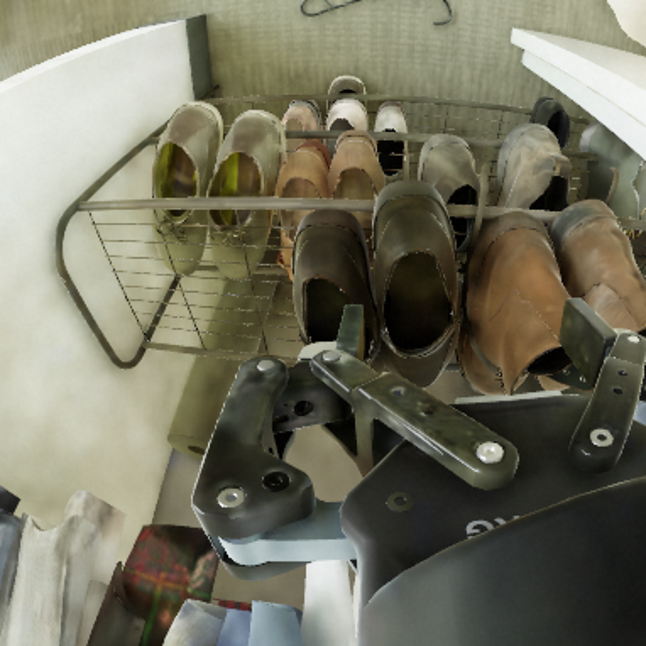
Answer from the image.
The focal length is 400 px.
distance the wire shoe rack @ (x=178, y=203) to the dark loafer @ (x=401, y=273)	10.3 inches.
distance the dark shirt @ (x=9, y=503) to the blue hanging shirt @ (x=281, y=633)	12.8 inches.
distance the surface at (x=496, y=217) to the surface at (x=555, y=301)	4.8 inches.
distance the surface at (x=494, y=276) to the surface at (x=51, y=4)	47.4 inches.
